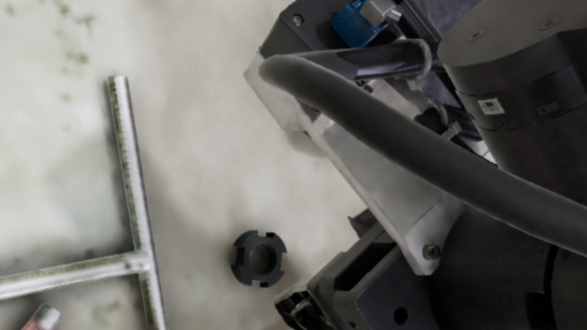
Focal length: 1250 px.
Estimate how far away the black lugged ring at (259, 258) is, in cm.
54.3
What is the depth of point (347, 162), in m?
0.40
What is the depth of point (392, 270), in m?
0.40
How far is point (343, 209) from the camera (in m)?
0.57
